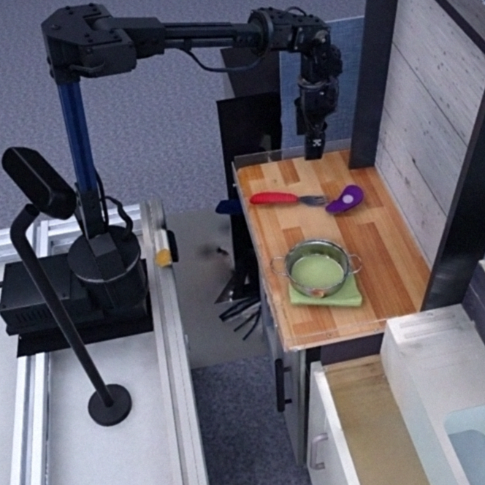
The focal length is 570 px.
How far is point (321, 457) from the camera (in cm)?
92.0
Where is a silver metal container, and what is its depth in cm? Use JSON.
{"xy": [300, 250], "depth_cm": 84.8}
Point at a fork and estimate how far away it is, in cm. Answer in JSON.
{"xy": [266, 199], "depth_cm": 94.2}
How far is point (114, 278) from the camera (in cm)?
74.2
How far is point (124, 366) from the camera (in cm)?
81.3
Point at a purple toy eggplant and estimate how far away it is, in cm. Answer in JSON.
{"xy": [353, 192], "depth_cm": 93.5}
